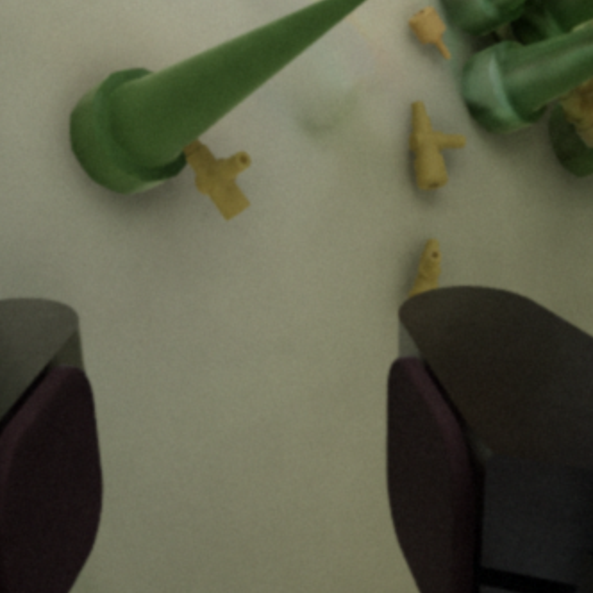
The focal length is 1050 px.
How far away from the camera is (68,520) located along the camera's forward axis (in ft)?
0.466

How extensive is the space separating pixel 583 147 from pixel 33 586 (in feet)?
0.966

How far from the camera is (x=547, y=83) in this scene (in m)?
0.342

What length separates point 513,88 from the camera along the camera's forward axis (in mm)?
350

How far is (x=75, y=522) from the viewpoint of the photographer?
0.475 feet

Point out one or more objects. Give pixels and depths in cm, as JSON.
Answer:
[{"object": "yellow valve", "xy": [431, 161], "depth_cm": 33.3}, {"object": "small plastic fitting", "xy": [429, 33], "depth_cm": 34.6}]

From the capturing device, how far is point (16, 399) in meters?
0.130

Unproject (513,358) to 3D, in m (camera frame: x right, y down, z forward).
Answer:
(0.028, 0.008, 0.136)

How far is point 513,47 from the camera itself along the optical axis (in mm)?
360

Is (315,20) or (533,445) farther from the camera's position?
(315,20)

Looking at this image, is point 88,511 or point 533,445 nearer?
point 533,445

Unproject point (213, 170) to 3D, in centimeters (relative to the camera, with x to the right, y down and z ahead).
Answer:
(-2.0, -3.1, 25.4)

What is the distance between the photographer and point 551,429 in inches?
4.73

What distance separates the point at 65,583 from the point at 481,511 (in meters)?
0.058

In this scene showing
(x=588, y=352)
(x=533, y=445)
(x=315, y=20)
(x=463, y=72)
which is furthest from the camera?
(x=463, y=72)

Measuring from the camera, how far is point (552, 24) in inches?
14.81

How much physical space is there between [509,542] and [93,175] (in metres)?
0.175
